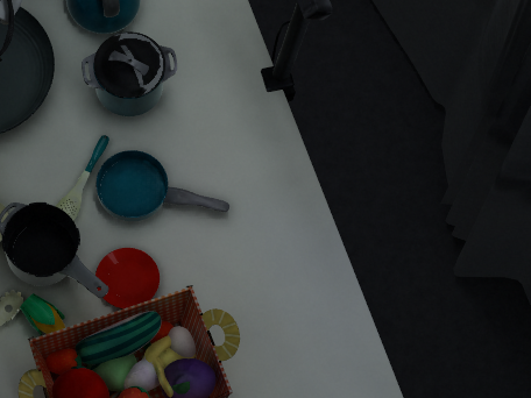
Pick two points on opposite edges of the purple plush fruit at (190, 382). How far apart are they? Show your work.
Actual size ≈ 6.8 cm
Opposite edges: (169, 382), (215, 382)
Apparent size = 215 - 169 = 46 px
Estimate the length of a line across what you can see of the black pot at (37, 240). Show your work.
Actual size ≈ 11.7 cm
Opposite edges: (14, 272), (80, 238)
Apparent size = √((80 - 14)² + (272 - 238)²) = 74 px
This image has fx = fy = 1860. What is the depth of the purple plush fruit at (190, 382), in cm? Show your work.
Depth = focal length · actual size / apparent size = 1860 · 6.8 / 46 = 275.0 cm
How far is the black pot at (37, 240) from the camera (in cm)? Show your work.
Depth = focal length · actual size / apparent size = 1860 · 11.7 / 74 = 294.1 cm
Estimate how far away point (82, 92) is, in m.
2.993
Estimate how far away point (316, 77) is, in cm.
386.5
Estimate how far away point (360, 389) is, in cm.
282.9
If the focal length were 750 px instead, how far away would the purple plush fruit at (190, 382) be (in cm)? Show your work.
Depth = focal length · actual size / apparent size = 750 · 6.8 / 46 = 110.9 cm
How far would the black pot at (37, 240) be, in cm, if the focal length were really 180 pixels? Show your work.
Depth = focal length · actual size / apparent size = 180 · 11.7 / 74 = 28.5 cm
